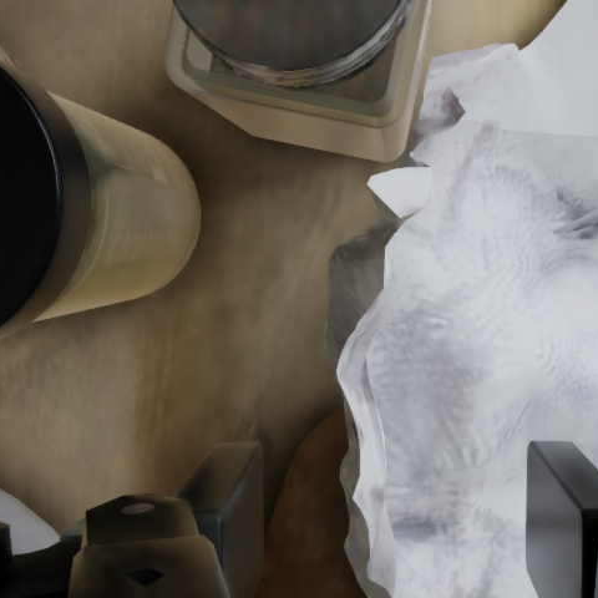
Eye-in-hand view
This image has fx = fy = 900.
What up/down adjustment of the end effector, in its own frame, centers it on point <409, 300>, in m?
=> 0.027 m up
Point <320, 87> is the target. How far do I shift sideways and vertically to align, in m?
=> 0.012 m left, 0.068 m up
Along the approach direction, how far must the gripper still advance to reach point <320, 87>, in m?
=> 0.012 m
What's the distance to point <409, 300> from the camera position, in m?
=> 0.210 m
Is point <409, 300> left or right of the gripper, and by how much, in m?
=> 0.005 m right
